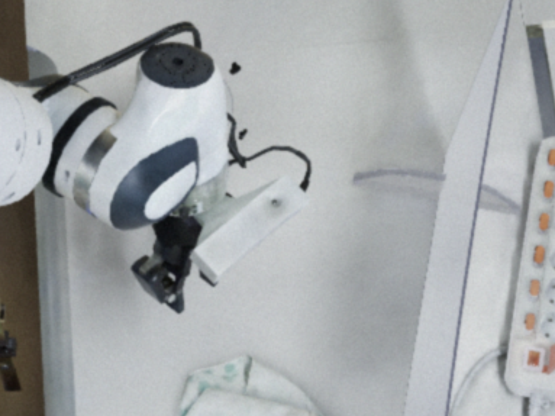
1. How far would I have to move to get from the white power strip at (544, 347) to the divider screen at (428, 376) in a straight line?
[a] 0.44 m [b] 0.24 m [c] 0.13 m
b
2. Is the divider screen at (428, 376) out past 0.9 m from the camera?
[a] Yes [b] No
a
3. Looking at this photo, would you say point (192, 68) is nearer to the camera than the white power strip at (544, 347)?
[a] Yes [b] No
a
